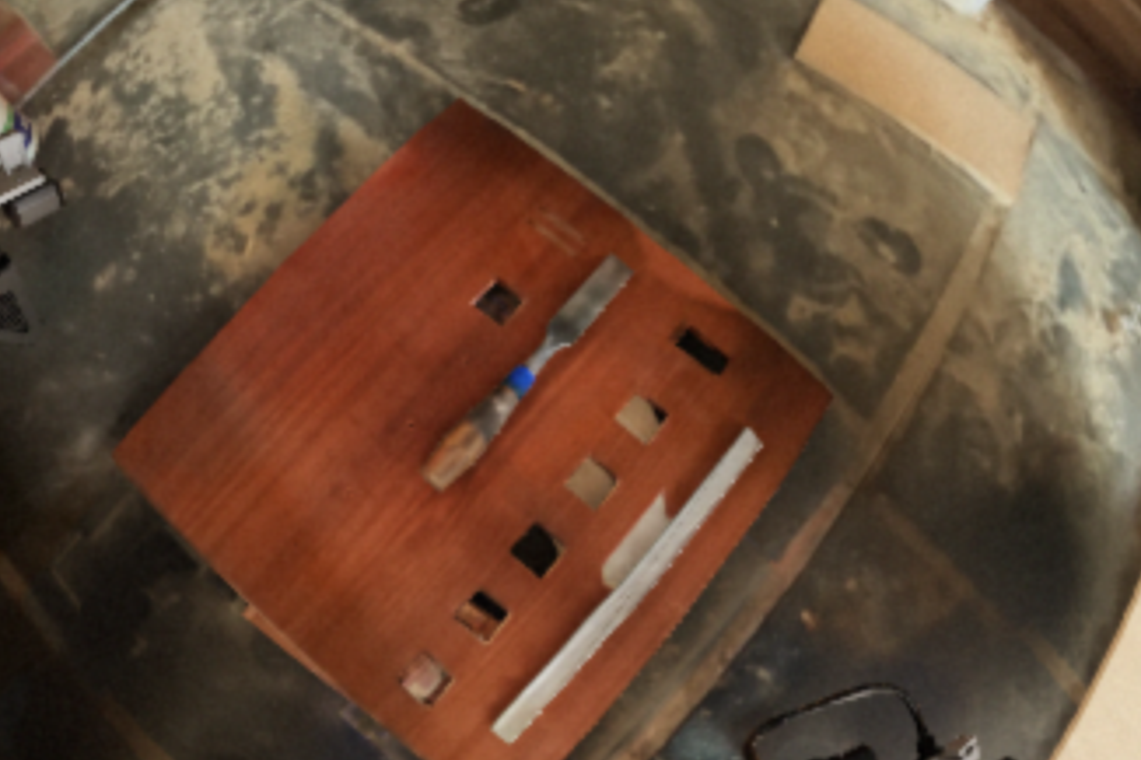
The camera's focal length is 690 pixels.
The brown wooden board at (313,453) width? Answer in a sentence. The physical width of the brown wooden board at (313,453) comes out to 474 millimetres.
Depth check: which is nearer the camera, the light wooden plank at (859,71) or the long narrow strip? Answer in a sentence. Of the light wooden plank at (859,71) and the long narrow strip, nearest the camera position is the long narrow strip.
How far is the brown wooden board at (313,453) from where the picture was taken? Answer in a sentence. The brown wooden board at (313,453) is at a depth of 579 millimetres.
